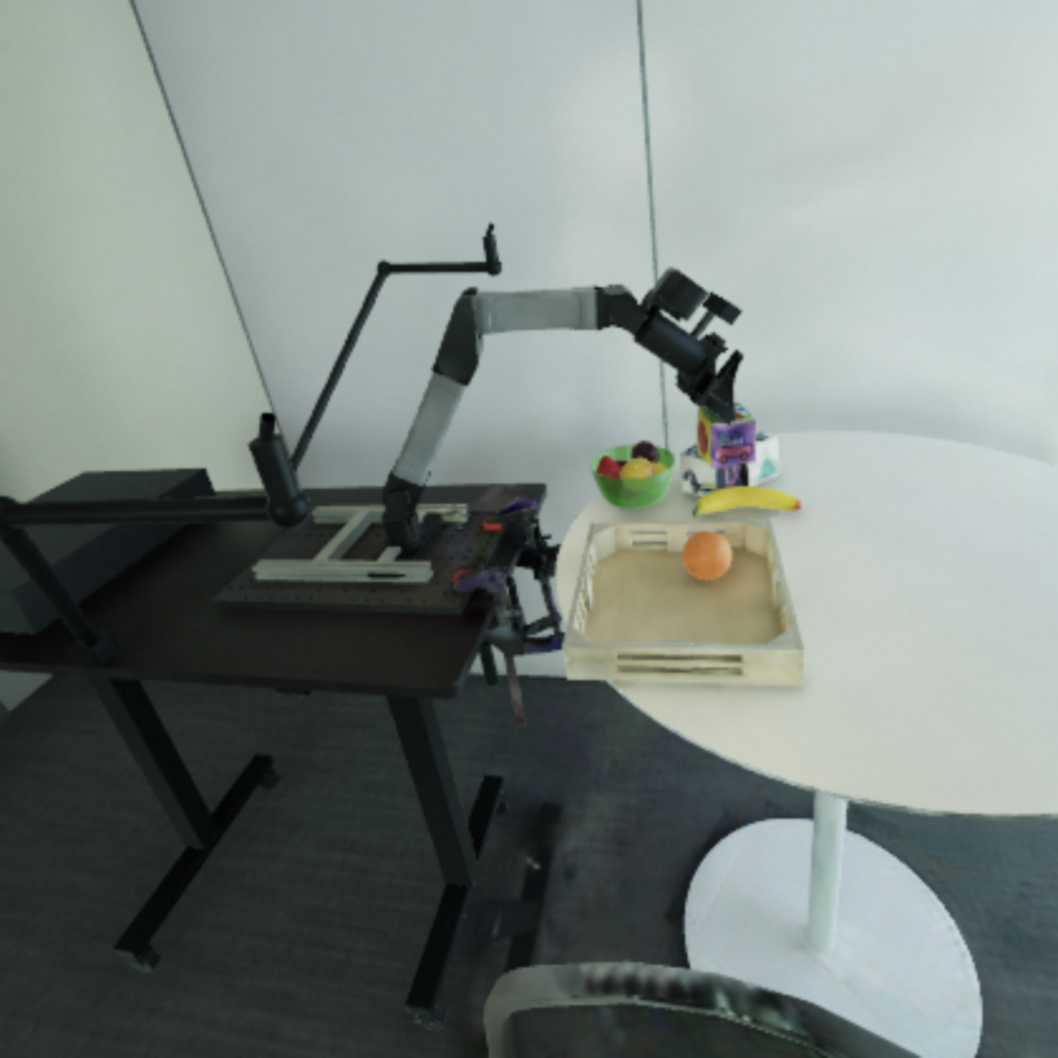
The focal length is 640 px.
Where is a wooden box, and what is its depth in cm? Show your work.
Pixel: (749, 636)
Edge pixels: (571, 602), (790, 602)
Apparent span = 790 − 571 = 219 px
True span ≈ 28.0 cm
Distance = focal length × true span ÷ apparent span = 640 × 28.0 ÷ 219 = 81.8 cm
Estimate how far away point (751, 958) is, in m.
1.432
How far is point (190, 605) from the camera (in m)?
1.114
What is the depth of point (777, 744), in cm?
68.1
